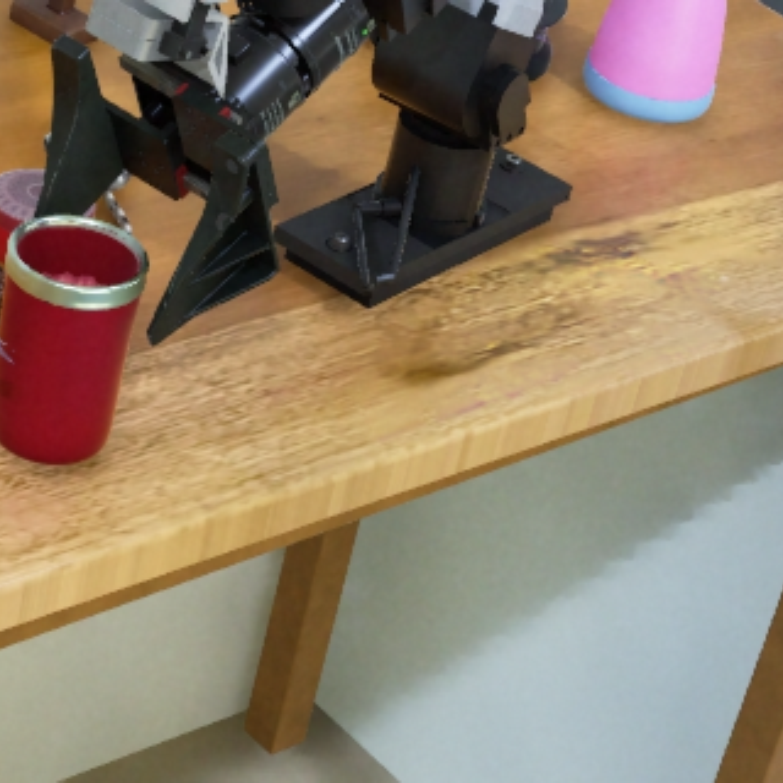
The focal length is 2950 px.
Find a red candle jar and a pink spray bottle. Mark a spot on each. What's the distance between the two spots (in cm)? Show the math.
Red candle jar: pixel (77, 336), depth ≈ 150.3 cm
Pink spray bottle: pixel (647, 42), depth ≈ 198.0 cm
Difference across the image ≈ 42.0 cm
Depth difference = 198.0 - 150.3 = 47.7 cm
Total distance = √(difference across the image² + depth difference²) = √(42.0² + 47.7²) = 63.6 cm
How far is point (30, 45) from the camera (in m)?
1.947
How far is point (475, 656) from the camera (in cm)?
267.1
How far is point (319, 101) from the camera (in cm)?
195.1
